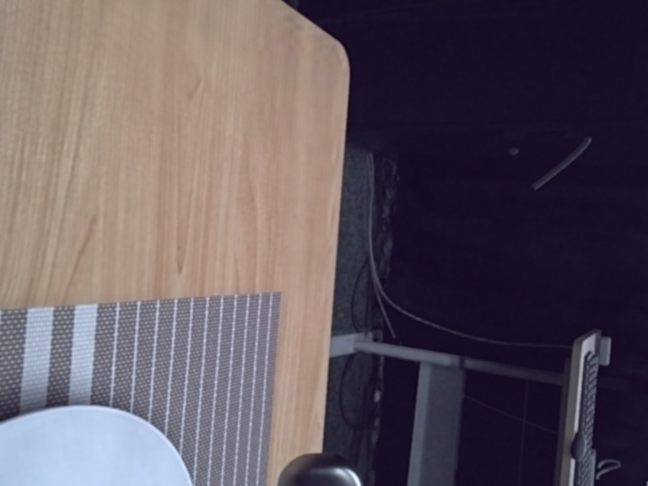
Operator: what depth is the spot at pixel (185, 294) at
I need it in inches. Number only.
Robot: 12.6
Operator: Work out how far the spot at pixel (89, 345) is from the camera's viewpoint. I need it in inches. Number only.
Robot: 10.4
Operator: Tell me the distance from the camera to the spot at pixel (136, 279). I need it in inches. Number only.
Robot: 11.4
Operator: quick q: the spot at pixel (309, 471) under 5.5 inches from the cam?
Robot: Yes.
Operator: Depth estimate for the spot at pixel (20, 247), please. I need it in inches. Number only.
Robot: 9.2
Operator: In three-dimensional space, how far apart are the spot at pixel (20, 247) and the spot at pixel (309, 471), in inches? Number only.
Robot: 7.6
